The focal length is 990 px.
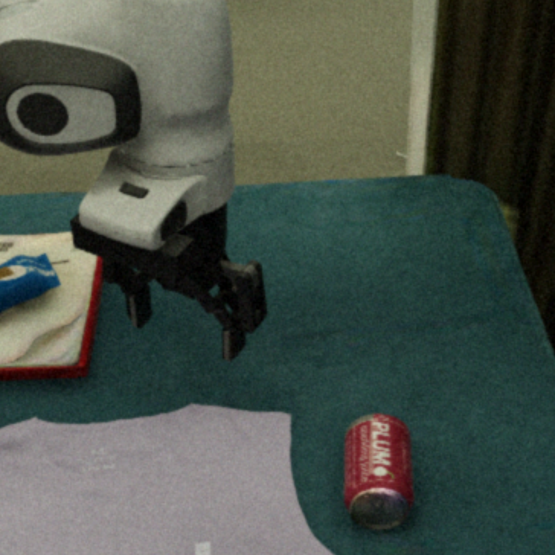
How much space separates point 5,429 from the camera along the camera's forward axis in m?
0.946

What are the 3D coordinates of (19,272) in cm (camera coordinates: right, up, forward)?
(-26.5, 0.4, 105.9)

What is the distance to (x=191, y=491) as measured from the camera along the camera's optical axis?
2.901ft

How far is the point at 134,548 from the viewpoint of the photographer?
841mm

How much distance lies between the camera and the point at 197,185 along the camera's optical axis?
74.0cm

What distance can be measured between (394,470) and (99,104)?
379 mm

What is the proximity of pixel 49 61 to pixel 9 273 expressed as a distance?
43.3 cm

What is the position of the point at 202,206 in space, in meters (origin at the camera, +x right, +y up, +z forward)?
(-0.055, 0.052, 0.755)

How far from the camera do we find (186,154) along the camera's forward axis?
2.391 feet

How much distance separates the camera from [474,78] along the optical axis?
4.189 feet

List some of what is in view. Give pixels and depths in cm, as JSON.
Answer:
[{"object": "blue snack packet", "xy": [19, 276], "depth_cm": 105.4}, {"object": "red drink can", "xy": [368, 467], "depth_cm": 82.7}, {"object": "red flat box", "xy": [84, 357], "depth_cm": 100.6}]

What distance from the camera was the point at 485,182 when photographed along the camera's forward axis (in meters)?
1.369

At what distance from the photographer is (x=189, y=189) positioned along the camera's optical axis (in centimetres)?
73.6

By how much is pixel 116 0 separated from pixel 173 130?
0.314 feet
